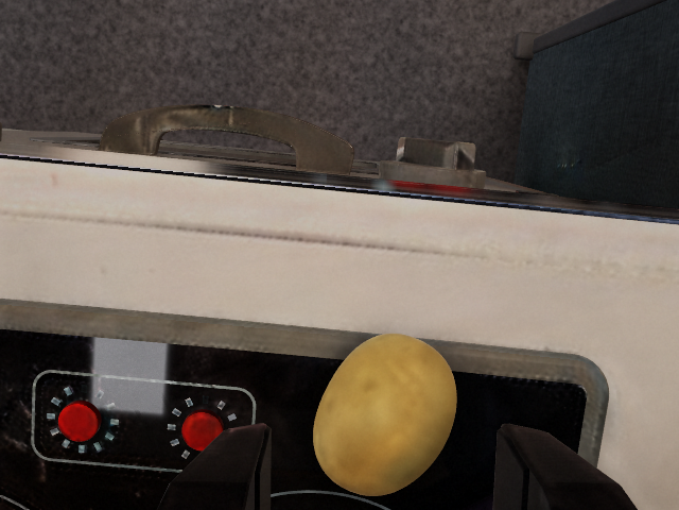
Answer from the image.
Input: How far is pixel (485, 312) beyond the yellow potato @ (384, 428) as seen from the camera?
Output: 3.1 cm
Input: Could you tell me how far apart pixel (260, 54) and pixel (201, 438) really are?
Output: 67.4 cm
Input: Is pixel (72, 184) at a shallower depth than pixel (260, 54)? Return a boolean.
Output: true
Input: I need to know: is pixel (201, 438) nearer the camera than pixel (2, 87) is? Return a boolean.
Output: true
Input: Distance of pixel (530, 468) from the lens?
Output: 14.3 cm
